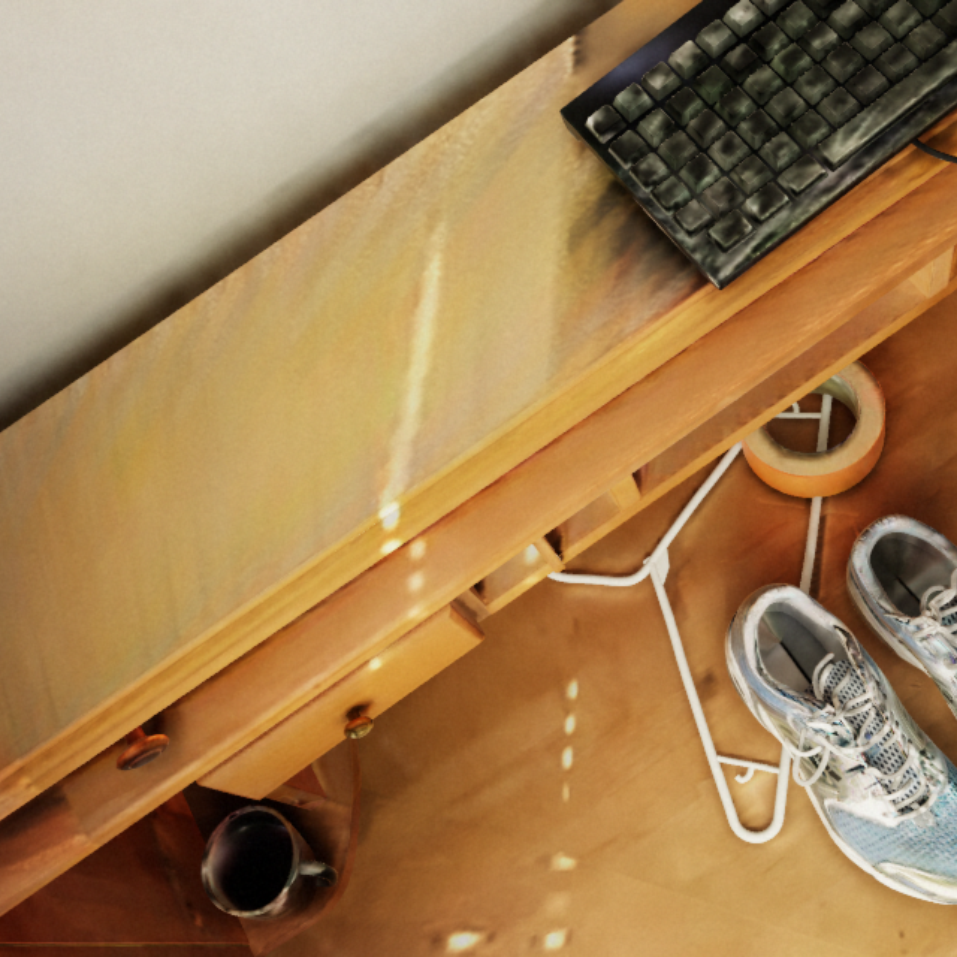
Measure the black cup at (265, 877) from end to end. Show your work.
Actual size ~ 10.1 cm
Opposite edges: (216, 826), (301, 915)
Apparent size = sqrt((301 - 216)**2 + (915 - 826)**2) = 123 px
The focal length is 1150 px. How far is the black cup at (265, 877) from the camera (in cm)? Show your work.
Distance from the camera = focal length * actual size / apparent size = 1150 * 10.1 / 123 = 94.4 cm
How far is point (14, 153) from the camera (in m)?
0.58
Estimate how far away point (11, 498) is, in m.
0.65
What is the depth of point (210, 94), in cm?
61.5
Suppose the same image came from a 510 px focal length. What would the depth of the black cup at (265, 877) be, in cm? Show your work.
Distance from the camera = focal length * actual size / apparent size = 510 * 10.1 / 123 = 41.9 cm
